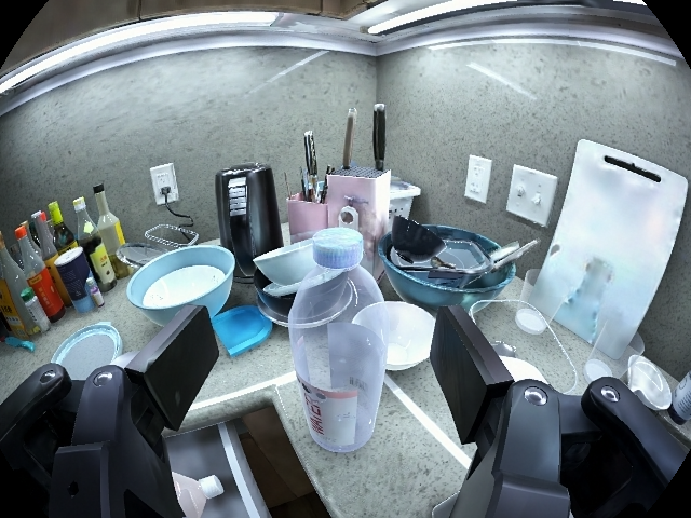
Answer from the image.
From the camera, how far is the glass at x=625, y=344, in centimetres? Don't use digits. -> twenty-seven centimetres
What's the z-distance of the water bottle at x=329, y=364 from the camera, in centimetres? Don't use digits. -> eighteen centimetres
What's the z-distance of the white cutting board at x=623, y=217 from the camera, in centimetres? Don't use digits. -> thirty centimetres
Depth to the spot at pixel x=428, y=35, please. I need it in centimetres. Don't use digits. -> fifty-seven centimetres
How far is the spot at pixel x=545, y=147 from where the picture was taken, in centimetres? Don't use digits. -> forty-four centimetres
